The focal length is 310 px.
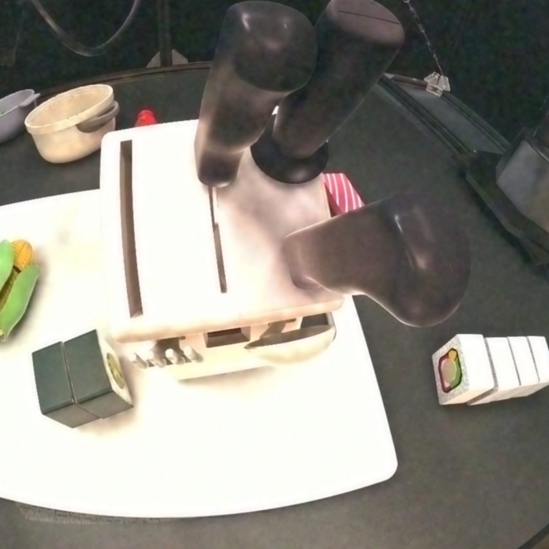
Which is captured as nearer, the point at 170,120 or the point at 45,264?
the point at 45,264

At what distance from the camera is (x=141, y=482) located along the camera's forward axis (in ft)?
0.430

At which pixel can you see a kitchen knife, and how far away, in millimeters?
[267,33], 32 millimeters

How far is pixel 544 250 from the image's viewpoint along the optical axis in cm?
25.1

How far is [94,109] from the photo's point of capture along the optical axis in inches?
10.58

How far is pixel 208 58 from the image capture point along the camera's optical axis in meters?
0.493

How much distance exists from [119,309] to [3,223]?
0.285 metres

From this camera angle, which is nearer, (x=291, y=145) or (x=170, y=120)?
(x=291, y=145)

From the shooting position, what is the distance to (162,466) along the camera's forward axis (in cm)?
13.8

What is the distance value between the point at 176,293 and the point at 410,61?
2.449ft

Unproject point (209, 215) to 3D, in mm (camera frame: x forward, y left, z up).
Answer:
(84, 18, 16)

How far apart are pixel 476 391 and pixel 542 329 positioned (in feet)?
0.490

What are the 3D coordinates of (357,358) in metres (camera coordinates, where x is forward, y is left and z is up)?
(0.187, -0.052, -0.053)

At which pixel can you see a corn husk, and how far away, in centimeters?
(4,259), 15.9 centimeters

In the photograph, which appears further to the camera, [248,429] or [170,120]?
[170,120]

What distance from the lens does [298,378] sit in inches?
6.98

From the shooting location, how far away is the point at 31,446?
129 mm

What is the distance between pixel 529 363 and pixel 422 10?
0.689 metres

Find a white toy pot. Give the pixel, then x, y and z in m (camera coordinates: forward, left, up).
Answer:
(88, 112), at (0.264, 0.200, 0.173)

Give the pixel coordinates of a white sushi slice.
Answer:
(469,362)

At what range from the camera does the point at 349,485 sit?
0.462 feet
